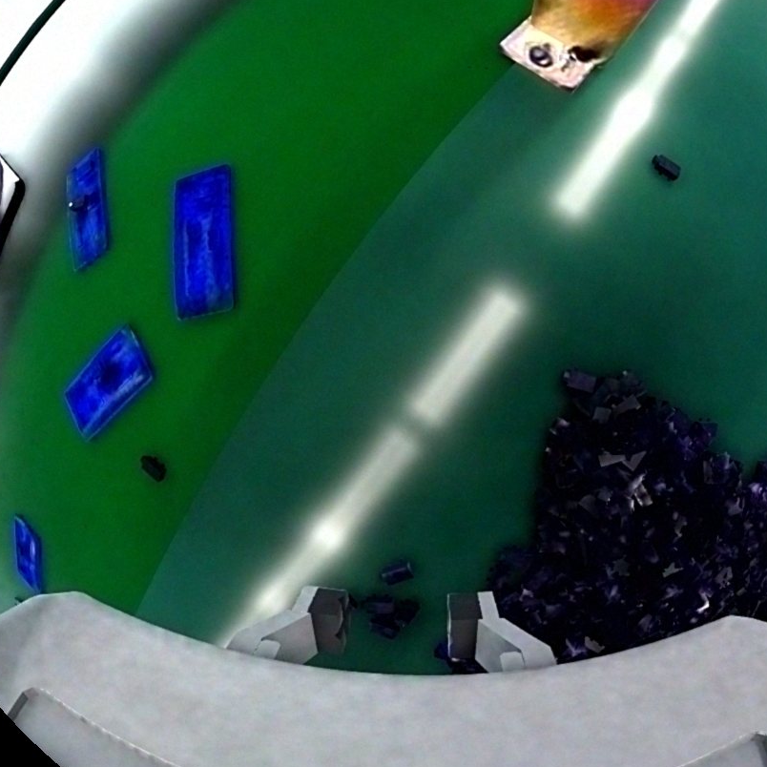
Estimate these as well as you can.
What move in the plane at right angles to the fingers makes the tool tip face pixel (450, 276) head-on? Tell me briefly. About 1.8 centimetres right and 11.4 centimetres up.
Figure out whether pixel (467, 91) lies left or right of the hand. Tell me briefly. Going by the photo, right.
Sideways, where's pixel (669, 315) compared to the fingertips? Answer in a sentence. That's 10.9 centimetres right.
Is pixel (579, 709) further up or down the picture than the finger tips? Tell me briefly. In the picture, pixel (579, 709) appears further down.
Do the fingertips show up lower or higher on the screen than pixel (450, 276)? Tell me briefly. The fingertips are lower in the image.
